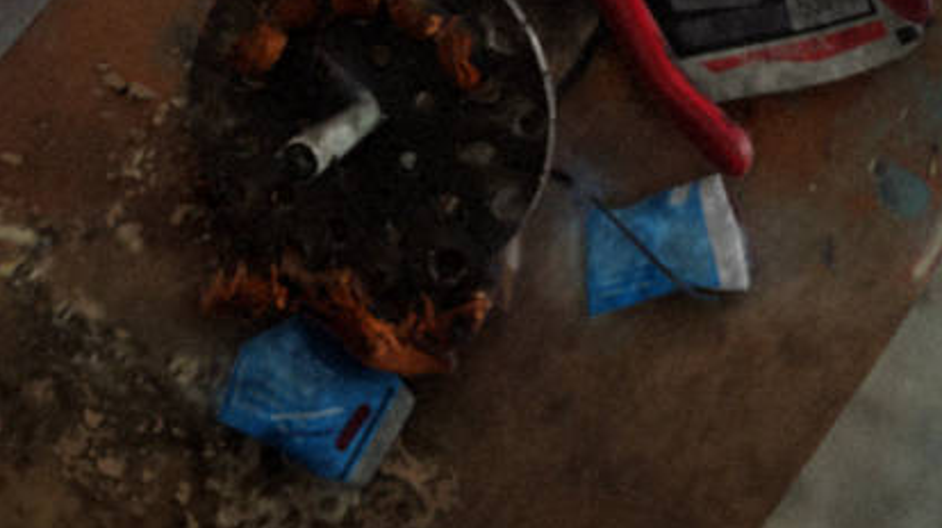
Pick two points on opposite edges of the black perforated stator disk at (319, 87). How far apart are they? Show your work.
Real size: about 14.2 cm
Opposite edges: (195, 45), (550, 166)
Size in the image = sqrt((550 - 195)^2 + (166 - 45)^2) = 375 px
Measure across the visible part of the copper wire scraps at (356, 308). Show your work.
Real size: about 10.7 cm
Opposite edges: (200, 282), (479, 329)
Size in the image = sqrt((479 - 200)^2 + (329 - 282)^2) = 283 px
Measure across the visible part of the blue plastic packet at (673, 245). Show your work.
Real size: about 6.0 cm
Opposite edges: (587, 261), (739, 233)
Size in the image = sqrt((739 - 587)^2 + (261 - 233)^2) = 155 px
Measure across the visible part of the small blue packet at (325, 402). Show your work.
Real size: about 6.5 cm
Opposite edges: (239, 354), (393, 441)
Size in the image = sqrt((393 - 239)^2 + (441 - 354)^2) = 177 px
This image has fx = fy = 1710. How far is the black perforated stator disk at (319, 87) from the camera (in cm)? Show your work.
Distance from the camera = focal length * real size / size in the image = 1710 * 14.2 / 375 = 64.8 cm
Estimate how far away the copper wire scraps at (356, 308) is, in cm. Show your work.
Distance from the camera = focal length * real size / size in the image = 1710 * 10.7 / 283 = 64.7 cm
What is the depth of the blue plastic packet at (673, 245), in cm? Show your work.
Distance from the camera = focal length * real size / size in the image = 1710 * 6.0 / 155 = 66.2 cm
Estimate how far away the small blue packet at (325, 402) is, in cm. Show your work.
Distance from the camera = focal length * real size / size in the image = 1710 * 6.5 / 177 = 62.8 cm
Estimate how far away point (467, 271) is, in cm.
63.1
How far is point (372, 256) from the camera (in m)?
0.643
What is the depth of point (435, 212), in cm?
63.1
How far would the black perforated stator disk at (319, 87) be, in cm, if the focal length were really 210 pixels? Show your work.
Distance from the camera = focal length * real size / size in the image = 210 * 14.2 / 375 = 8.0 cm
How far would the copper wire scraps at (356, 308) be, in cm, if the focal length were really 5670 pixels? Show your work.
Distance from the camera = focal length * real size / size in the image = 5670 * 10.7 / 283 = 214.4 cm
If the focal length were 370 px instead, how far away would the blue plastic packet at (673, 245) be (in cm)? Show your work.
Distance from the camera = focal length * real size / size in the image = 370 * 6.0 / 155 = 14.3 cm
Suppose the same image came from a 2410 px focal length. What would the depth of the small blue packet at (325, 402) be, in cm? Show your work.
Distance from the camera = focal length * real size / size in the image = 2410 * 6.5 / 177 = 88.5 cm
